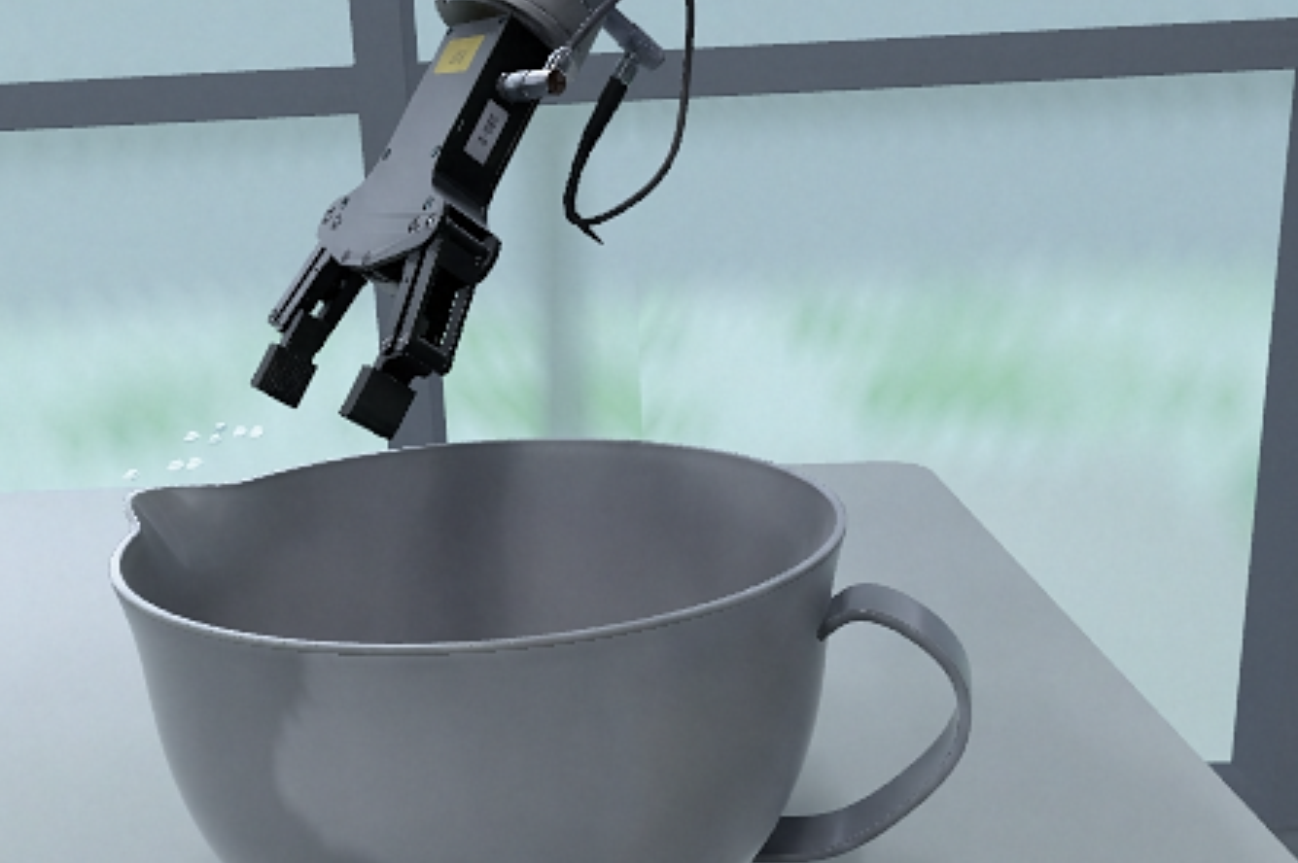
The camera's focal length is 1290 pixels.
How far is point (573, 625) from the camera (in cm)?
47.8
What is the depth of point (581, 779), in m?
0.29
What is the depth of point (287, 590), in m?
0.44
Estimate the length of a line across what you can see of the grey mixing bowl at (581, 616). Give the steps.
True size ≈ 20.2 cm
Edges: (175, 779), (964, 653)
Size in the image = √((964 − 175)² + (779 − 653)²) = 799 px
